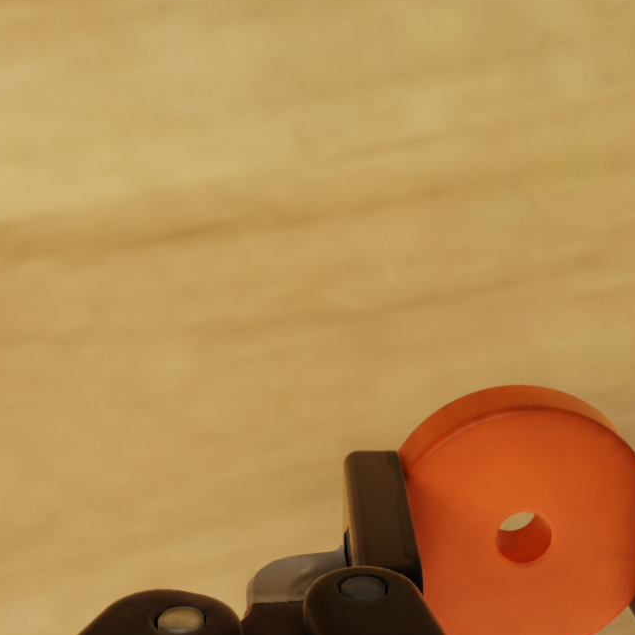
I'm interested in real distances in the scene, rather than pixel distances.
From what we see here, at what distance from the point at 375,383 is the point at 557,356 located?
37 millimetres

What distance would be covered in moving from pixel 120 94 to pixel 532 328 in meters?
0.092

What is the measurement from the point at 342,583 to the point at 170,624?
0.019 meters

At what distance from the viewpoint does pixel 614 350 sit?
0.803 ft

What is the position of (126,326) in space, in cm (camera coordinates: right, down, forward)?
(-3.7, 0.2, 23.8)

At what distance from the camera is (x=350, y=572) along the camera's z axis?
0.414 ft

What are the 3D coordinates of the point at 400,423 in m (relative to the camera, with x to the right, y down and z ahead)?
(0.017, 0.021, 0.246)

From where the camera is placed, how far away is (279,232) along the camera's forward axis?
235 mm

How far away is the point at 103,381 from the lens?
0.789ft

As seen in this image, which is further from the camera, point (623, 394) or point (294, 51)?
point (623, 394)

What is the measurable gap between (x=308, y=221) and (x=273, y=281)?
1.4 cm

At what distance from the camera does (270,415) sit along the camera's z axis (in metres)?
0.244

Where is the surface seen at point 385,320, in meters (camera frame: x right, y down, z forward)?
(0.013, 0.001, 0.241)

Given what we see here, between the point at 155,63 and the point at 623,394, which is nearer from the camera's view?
the point at 155,63

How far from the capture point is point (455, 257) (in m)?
0.238

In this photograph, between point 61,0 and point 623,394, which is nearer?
point 61,0

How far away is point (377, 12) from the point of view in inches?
8.89

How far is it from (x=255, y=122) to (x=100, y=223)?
0.035 m

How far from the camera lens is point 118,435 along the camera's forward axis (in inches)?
9.59

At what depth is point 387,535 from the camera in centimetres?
14.0

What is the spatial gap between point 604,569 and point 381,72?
0.107 meters
